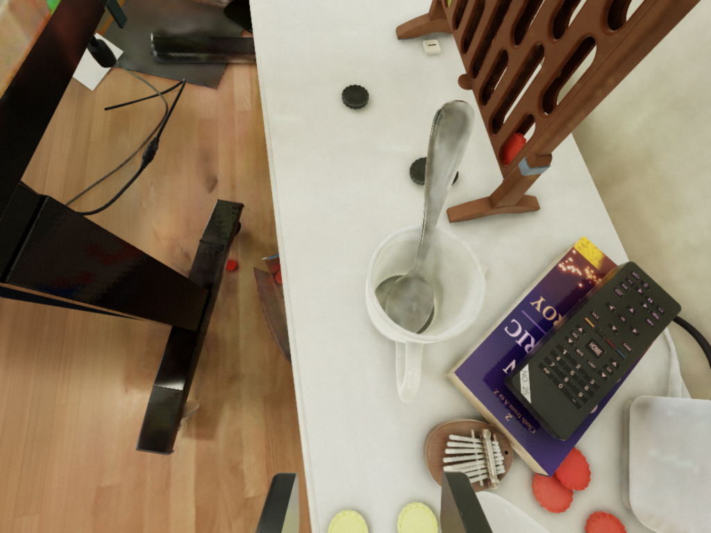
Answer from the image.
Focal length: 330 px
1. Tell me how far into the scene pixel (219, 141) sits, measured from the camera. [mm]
~1087 mm.
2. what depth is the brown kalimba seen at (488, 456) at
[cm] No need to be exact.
~26 cm.
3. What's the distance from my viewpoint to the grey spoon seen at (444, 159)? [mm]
~199 mm.
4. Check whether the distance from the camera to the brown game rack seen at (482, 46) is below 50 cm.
Yes.
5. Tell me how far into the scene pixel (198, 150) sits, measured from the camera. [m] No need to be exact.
~1.07 m.
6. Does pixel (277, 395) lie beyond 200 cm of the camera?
No.
